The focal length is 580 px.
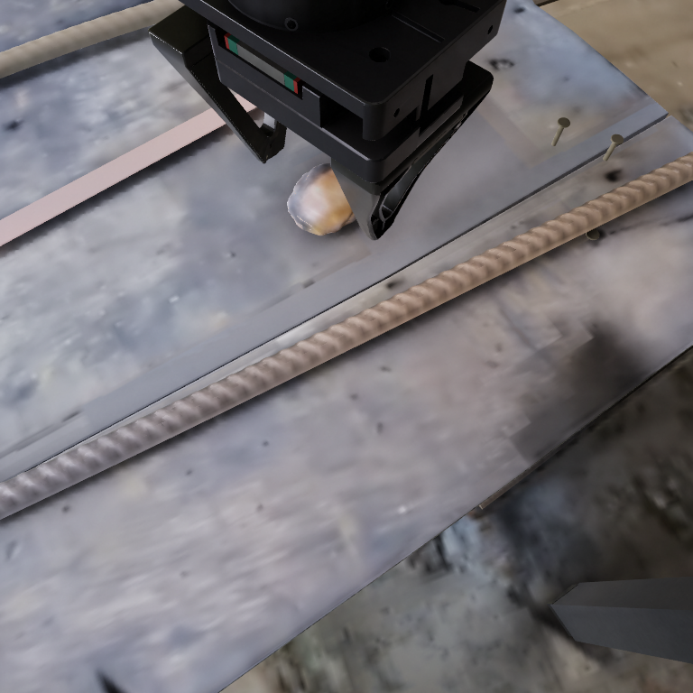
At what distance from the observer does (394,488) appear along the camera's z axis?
226 millimetres

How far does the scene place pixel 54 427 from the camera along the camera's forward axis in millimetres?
236

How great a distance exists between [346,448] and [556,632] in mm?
576

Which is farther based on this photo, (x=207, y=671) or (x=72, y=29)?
(x=72, y=29)

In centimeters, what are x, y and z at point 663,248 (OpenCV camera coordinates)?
(15.0, -4.6, 27.1)

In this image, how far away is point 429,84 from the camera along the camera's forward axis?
6.45 inches

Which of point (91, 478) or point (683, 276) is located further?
point (683, 276)

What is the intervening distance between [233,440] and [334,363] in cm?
5.3

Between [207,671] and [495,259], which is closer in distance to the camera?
[207,671]

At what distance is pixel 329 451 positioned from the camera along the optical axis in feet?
0.760

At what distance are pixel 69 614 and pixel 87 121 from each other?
237 mm

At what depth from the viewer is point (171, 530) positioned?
0.718 feet

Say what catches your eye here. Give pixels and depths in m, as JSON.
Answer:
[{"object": "long ribbed rod", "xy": [207, 402], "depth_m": 0.227}]

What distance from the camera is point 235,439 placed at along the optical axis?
233 millimetres

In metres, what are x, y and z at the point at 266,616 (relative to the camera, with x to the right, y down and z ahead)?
(-0.029, 0.097, 0.207)

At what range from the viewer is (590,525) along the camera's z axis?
716 mm

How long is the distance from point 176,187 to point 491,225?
156 millimetres

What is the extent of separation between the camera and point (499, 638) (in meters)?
0.665
